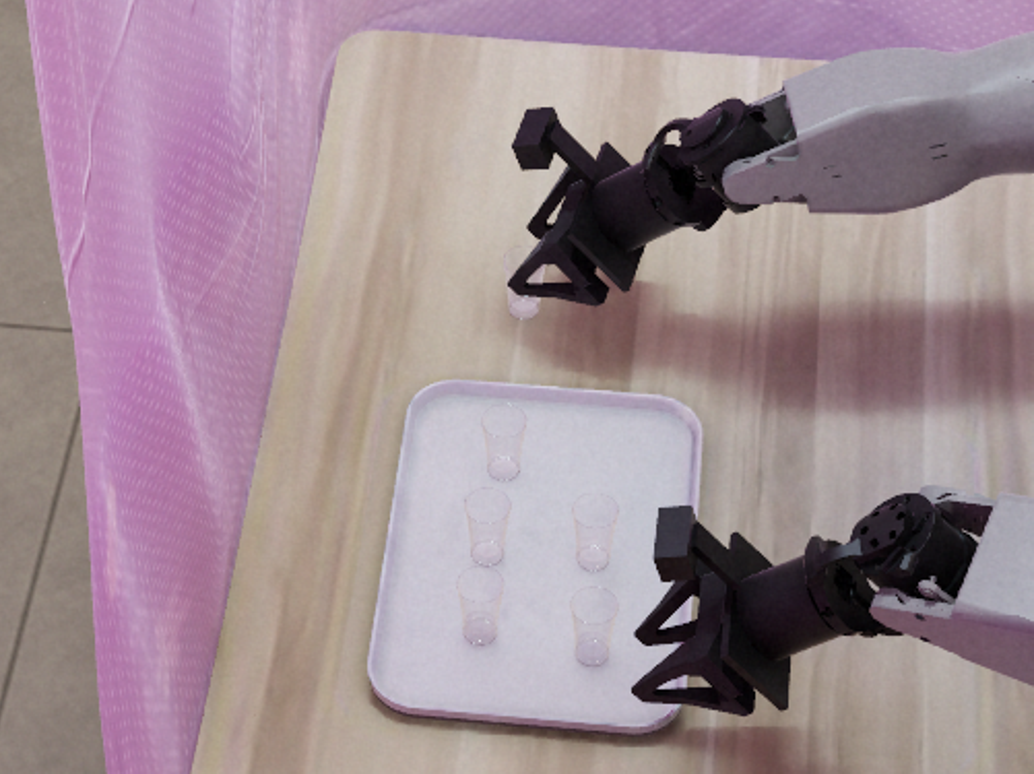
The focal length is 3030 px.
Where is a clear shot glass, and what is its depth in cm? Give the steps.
Pixel: (508, 450)
Opposite edges: (503, 405), (503, 480)
Size in pixels = 480 - 405 = 75 px
Physical size ≈ 5.7 cm
Depth = focal length × physical size / size in pixels = 3030 × 5.7 / 75 = 230.3 cm
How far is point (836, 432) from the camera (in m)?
2.264
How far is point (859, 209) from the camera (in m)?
2.152
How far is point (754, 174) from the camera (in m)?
2.138
